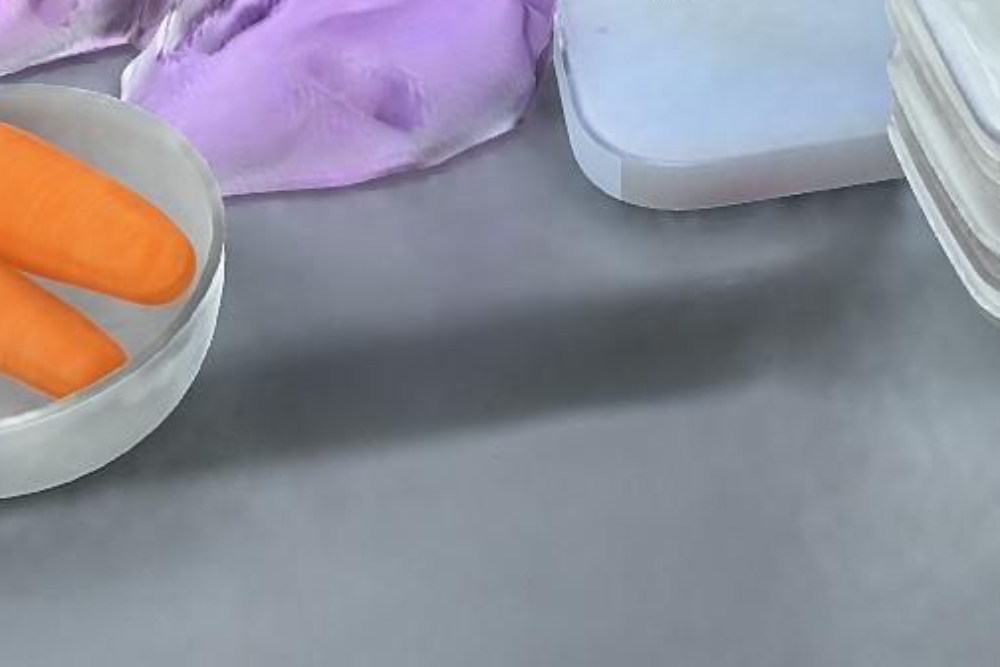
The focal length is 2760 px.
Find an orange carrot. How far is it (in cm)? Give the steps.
Location: (131, 245)
Edge pixels: (28, 273), (88, 164)
Size in the image = sqrt((88 - 28)^2 + (273 - 164)^2) = 124 px
Real size: about 4.6 cm
Depth = focal length * real size / size in the image = 2760 * 4.6 / 124 = 102.4 cm
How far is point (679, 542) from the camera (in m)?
0.958
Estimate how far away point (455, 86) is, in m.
1.124
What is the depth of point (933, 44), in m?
0.989
